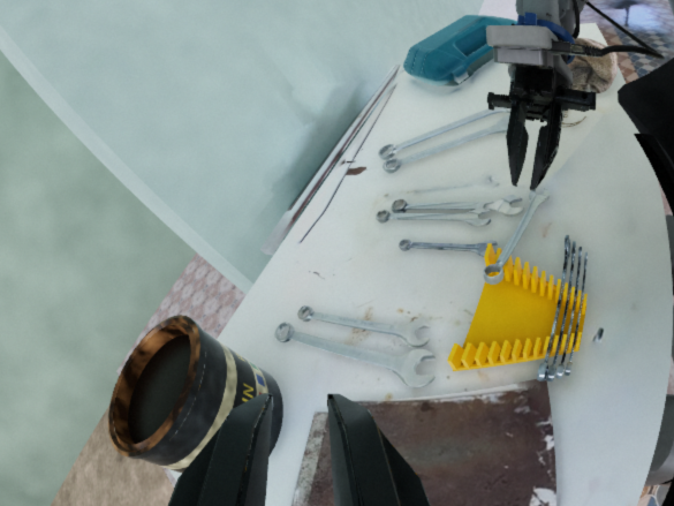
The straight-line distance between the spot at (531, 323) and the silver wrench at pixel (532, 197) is 0.14 m.
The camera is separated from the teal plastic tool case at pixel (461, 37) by 0.49 m.
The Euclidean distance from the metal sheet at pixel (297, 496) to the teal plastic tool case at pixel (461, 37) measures 0.72 m.
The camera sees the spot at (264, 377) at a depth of 0.32 m.
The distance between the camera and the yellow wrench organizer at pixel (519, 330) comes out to 0.24 m.
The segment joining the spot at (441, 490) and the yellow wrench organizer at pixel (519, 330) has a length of 0.14 m.
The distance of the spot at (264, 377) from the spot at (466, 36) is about 0.65 m.
